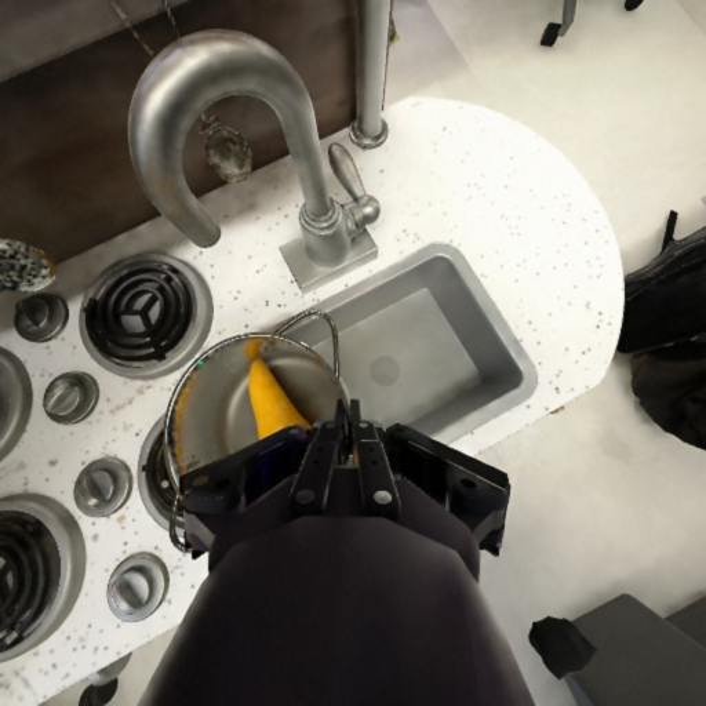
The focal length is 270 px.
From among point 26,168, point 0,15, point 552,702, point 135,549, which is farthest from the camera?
point 552,702

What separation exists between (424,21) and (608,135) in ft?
2.667

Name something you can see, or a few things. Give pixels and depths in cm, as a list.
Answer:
- hanging utensil (237, 163): 23.8 cm
- tap lever (350, 181): 24.8 cm
- desk chair (568, 15): 92.6 cm
- tap spout (203, 76): 10.5 cm
- hob knob (131, 596): 23.3 cm

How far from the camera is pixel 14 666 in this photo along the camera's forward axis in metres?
0.240

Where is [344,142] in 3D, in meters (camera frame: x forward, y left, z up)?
(0.316, 0.010, 0.244)

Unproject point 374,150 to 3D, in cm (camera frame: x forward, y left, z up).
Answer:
(31.4, -2.5, 23.3)

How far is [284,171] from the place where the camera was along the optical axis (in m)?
0.312

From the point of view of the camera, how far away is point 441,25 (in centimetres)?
104.1

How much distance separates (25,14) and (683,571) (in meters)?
1.455

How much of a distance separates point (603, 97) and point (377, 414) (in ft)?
4.836

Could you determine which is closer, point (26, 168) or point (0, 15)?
point (0, 15)

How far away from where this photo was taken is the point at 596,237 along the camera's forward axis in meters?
0.293

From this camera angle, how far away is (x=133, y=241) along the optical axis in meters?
0.301

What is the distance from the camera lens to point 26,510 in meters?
0.249

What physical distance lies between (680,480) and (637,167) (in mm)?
1015

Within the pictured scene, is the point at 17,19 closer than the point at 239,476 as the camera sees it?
No

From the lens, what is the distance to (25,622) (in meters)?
0.229

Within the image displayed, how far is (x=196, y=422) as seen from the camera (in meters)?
0.208
